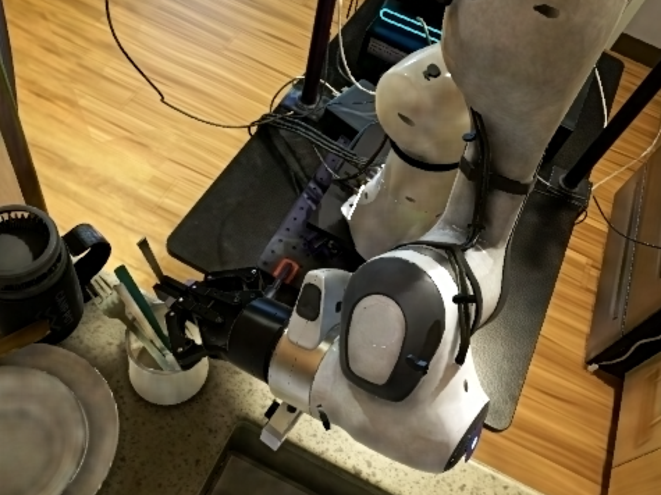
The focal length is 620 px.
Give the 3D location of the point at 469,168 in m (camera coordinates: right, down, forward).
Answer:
(0.115, -0.065, 0.519)

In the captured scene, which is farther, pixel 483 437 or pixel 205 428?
pixel 483 437

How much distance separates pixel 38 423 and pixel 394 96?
555 mm

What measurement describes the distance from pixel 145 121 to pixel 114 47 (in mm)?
372

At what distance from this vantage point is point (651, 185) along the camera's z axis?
2.03 metres

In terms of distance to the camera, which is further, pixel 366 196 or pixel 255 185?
pixel 255 185

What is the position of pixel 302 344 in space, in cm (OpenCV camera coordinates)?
(-2.4, 8.3, 53.6)

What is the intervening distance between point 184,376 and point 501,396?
496 millimetres

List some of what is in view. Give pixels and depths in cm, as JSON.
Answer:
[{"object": "metal utensil", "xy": [116, 307], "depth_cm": 70.4}, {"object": "teal utensil", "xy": [132, 288], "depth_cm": 70.7}, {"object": "wooden slotted spoon", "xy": [34, 330], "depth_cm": 71.2}, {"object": "black container", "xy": [42, 276], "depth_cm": 67.2}]

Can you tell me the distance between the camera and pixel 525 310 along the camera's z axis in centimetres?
104.8

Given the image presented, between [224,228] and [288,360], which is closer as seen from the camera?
[288,360]

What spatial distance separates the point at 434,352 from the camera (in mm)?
465

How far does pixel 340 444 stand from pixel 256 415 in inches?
4.44

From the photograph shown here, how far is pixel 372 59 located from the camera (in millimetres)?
1266

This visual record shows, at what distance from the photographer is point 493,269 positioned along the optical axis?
54.3 centimetres

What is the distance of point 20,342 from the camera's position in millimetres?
704

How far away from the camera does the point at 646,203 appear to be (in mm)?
2005

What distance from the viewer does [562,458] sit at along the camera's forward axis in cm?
175.8
